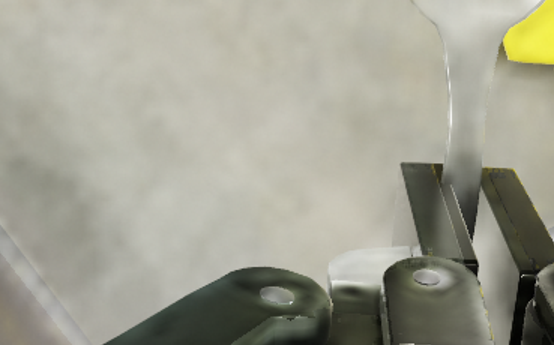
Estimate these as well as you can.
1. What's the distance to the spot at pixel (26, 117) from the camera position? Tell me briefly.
I'd say 426 mm.
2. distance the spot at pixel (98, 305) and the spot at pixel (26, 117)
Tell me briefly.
About 90 mm.
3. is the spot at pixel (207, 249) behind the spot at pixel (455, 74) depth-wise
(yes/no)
yes
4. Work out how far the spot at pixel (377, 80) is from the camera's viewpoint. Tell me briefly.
It's roughly 419 mm from the lens.
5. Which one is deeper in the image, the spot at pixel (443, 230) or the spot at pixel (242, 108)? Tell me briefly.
It would be the spot at pixel (242, 108).
